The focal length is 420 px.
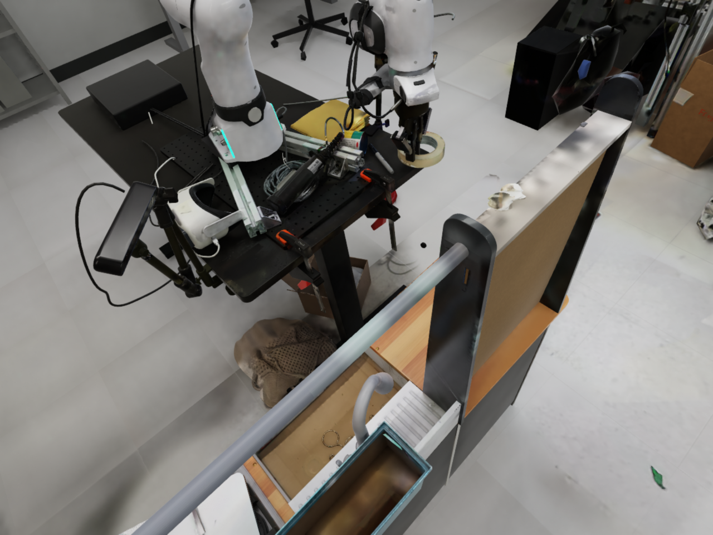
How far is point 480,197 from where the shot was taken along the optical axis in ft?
6.52

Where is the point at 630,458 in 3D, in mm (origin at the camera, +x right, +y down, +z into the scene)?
(809, 566, 1245)

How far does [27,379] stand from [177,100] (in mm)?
1258

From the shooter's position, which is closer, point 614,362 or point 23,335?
point 614,362

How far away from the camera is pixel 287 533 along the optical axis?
59.9 centimetres

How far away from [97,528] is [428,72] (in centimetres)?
159.2

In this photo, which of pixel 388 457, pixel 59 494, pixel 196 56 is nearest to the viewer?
pixel 388 457

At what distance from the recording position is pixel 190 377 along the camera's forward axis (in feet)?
5.21

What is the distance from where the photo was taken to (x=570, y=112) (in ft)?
7.56

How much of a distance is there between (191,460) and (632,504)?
1.34m

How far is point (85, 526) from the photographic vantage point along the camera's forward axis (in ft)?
4.31

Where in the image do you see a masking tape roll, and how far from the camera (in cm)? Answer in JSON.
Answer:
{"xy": [436, 141], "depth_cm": 101.8}

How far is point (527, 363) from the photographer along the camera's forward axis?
1092 millimetres

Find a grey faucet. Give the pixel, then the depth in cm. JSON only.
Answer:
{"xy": [380, 385], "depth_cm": 69.7}

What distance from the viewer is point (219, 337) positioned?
1684 mm

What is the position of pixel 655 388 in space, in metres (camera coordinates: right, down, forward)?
(0.965, 0.389, 1.360)

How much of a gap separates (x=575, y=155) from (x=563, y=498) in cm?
108.5

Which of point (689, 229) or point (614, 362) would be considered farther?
point (689, 229)

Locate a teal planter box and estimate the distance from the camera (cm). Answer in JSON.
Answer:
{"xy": [353, 502], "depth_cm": 65.8}

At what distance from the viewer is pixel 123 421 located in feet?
4.97
